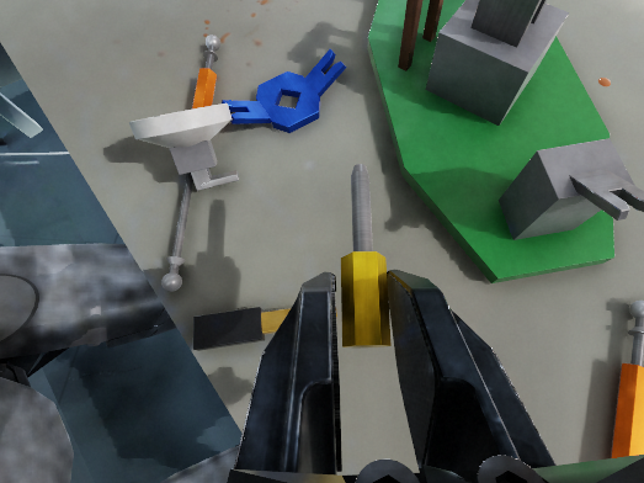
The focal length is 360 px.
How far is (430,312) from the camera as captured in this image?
0.228 ft

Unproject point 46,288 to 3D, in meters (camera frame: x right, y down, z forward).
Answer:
(-0.224, 0.039, 0.308)

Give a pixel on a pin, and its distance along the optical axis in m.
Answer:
(362, 266), 0.100 m

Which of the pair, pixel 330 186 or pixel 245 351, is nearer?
pixel 245 351

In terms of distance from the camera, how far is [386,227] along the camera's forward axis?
7.20 inches

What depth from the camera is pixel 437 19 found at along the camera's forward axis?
0.202 m

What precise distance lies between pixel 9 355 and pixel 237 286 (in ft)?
0.795

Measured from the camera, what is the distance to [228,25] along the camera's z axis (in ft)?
0.813

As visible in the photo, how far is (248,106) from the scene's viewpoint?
20.5cm

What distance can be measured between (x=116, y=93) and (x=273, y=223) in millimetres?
139

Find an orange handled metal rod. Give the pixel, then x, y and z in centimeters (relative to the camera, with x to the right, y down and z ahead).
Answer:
(176,280), at (-6.8, 1.8, 17.4)

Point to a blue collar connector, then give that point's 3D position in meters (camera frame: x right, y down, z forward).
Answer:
(262, 107), at (-0.033, -0.077, 0.210)

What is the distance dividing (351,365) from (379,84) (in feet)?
0.516

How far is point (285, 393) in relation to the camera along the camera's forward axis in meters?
0.062

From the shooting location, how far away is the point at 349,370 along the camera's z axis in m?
0.159

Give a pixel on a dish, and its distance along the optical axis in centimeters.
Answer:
[165, 129], 16.1 centimeters

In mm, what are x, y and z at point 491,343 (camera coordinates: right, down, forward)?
(78, 46, 157)

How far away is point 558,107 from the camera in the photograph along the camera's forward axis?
0.619 ft

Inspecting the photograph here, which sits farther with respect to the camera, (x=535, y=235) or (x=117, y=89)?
(x=117, y=89)

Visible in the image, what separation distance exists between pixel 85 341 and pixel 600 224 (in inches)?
15.80

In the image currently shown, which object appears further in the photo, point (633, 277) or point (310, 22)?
point (310, 22)
